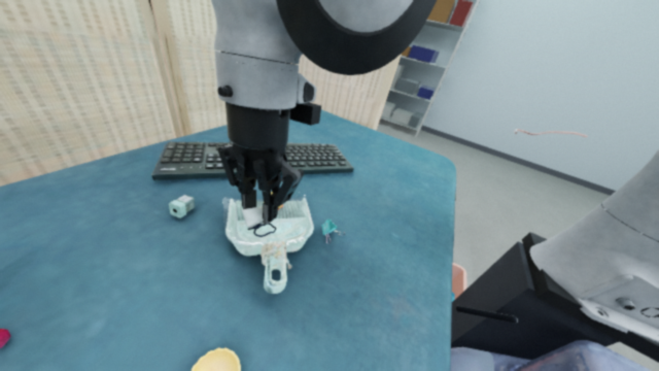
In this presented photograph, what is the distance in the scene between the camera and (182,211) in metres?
0.359

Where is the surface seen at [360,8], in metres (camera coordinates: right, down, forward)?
(0.017, -0.096, 0.118)

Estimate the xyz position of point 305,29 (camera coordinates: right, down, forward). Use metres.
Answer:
(-0.015, -0.097, 0.133)

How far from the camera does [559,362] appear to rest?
323mm

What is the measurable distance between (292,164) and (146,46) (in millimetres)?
624

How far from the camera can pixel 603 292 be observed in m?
0.342

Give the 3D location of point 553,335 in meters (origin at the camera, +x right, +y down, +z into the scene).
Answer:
(0.427, 0.286, 0.411)

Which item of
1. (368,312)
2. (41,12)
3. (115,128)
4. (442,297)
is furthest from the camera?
(115,128)

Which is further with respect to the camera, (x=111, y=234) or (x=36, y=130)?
(x=36, y=130)

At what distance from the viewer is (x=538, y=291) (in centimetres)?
38.7

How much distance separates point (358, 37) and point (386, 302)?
330 mm

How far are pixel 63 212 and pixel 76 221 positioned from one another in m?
0.031

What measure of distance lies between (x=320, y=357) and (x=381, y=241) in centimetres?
21.7

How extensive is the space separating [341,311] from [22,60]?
88.0 centimetres

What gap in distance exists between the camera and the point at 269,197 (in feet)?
0.983

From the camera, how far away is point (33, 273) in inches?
10.26

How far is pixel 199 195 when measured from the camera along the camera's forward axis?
41.7cm

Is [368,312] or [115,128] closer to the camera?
[368,312]

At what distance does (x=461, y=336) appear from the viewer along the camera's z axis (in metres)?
0.528

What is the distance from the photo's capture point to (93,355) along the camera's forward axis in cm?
21.5

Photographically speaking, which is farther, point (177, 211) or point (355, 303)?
point (177, 211)

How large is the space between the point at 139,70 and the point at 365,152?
76.3 centimetres

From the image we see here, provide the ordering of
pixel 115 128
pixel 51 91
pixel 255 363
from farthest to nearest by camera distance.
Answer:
1. pixel 115 128
2. pixel 51 91
3. pixel 255 363
